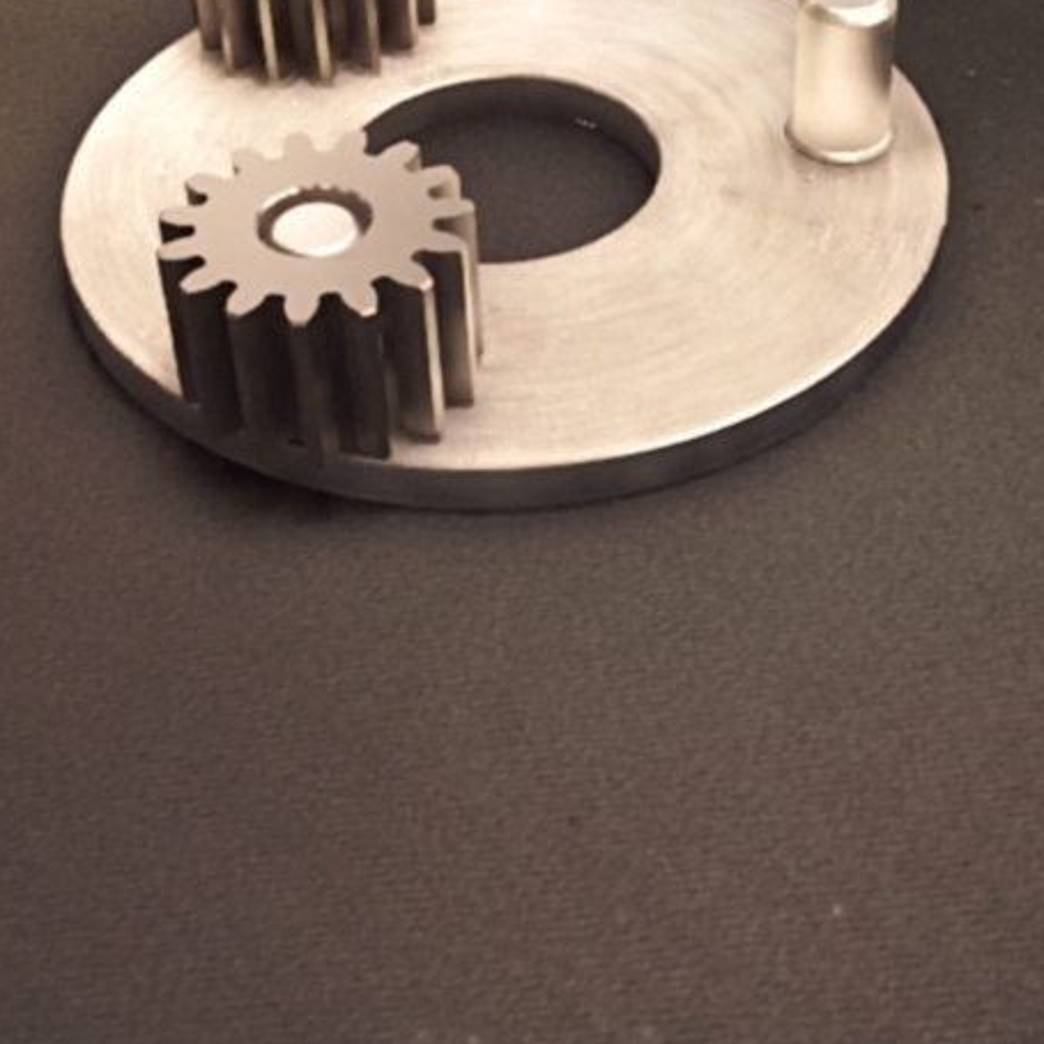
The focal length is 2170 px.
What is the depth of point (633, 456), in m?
0.29
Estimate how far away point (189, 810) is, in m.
0.25
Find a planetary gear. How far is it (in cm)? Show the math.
Location: (364, 359)
Edges: (167, 325), (477, 271)
Size in pixels = sqrt((477 - 167)**2 + (325 - 271)**2) = 315 px
Real size ~ 4.2 cm
Distance from the camera = focal length * real size / size in pixels = 2170 * 4.2 / 315 = 28.9 cm
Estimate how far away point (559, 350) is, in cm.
30.2
